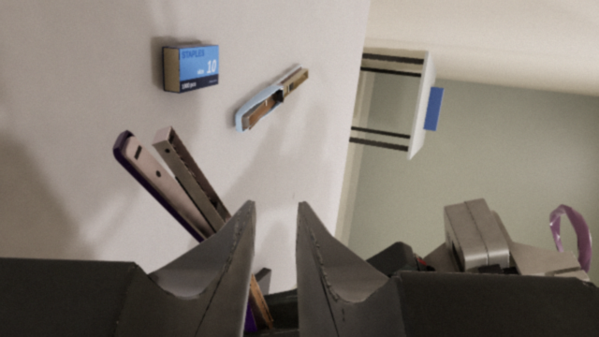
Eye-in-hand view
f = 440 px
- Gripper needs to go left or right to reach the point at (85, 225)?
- Left for the point at (85, 225).
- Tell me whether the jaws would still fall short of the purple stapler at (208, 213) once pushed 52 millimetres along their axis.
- no
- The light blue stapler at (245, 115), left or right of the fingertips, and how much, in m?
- 0.042 metres to the left or so.
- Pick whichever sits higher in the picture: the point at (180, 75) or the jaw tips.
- In the picture, the point at (180, 75) appears higher than the jaw tips.
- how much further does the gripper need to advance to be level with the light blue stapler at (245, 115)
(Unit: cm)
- Approx. 19.7 centimetres.
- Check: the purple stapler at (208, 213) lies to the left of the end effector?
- yes
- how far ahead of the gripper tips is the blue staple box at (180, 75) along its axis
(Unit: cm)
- Approx. 13.9 centimetres.
